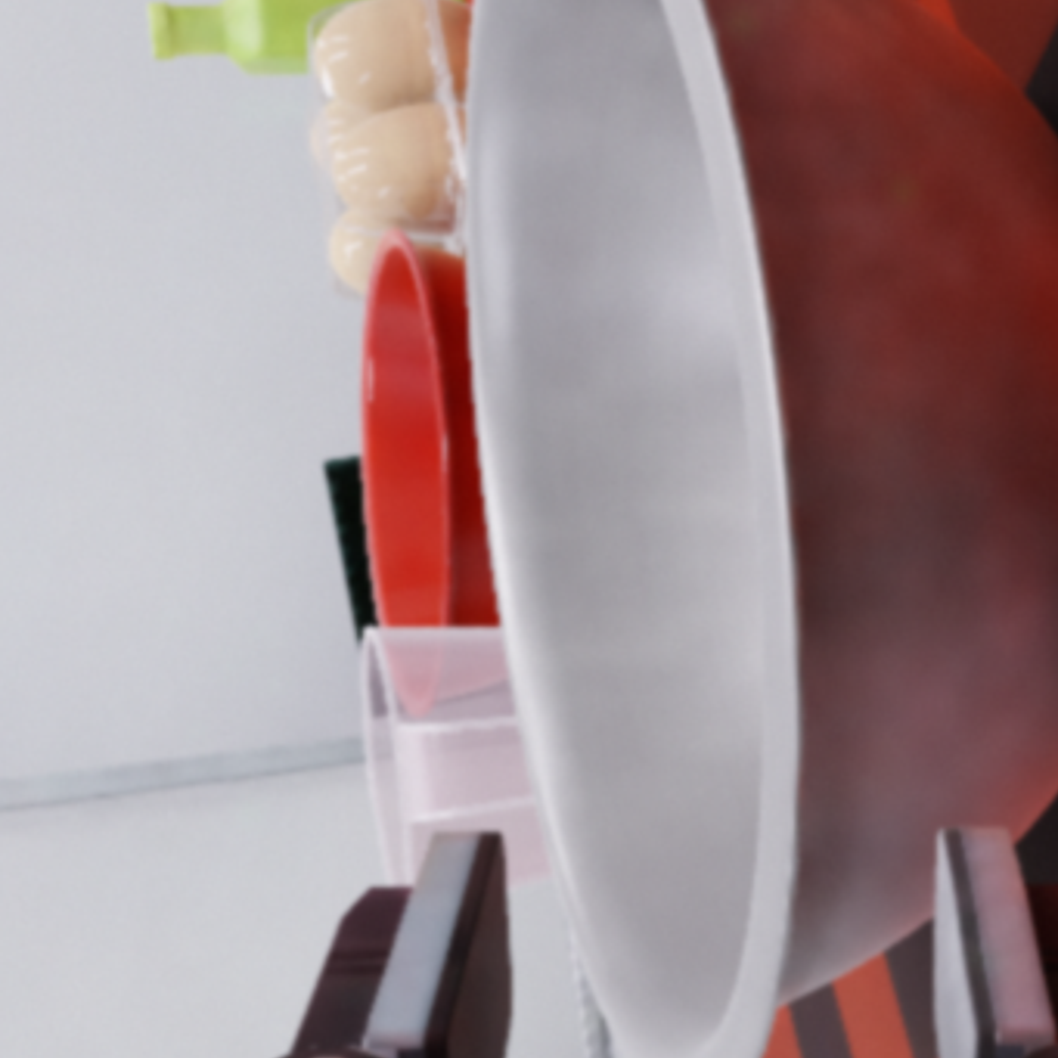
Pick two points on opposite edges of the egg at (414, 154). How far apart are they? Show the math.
True size ≈ 3.8 cm
Edge pixels: (407, 105), (425, 216)
Size in pixels = √((425 - 407)² + (216 - 105)²) = 112 px
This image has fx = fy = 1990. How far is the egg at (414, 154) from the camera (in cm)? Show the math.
Distance from the camera = focal length · true size / size in pixels = 1990 · 3.8 / 112 = 67.5 cm
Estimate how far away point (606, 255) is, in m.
0.38
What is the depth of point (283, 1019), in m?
1.50
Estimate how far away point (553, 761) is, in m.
0.38
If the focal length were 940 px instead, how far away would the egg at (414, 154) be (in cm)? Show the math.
Distance from the camera = focal length · true size / size in pixels = 940 · 3.8 / 112 = 31.9 cm
